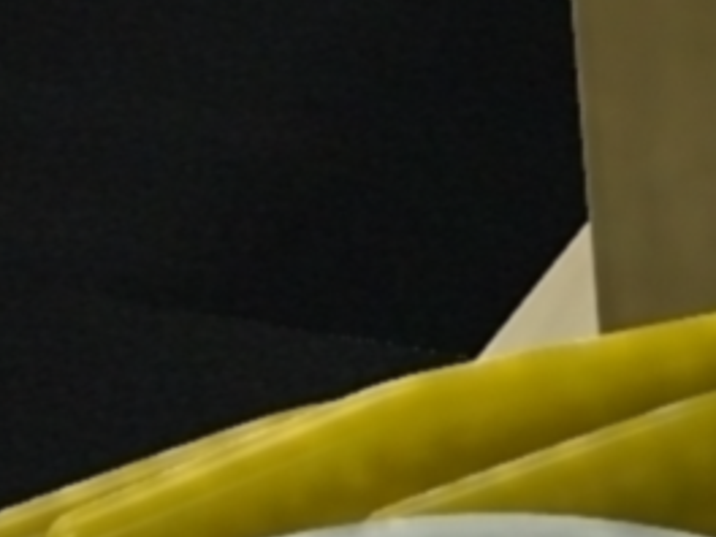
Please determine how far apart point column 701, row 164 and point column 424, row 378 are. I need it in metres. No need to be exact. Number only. 0.11
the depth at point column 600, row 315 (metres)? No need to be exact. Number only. 0.69
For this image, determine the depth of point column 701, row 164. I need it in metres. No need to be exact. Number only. 0.67
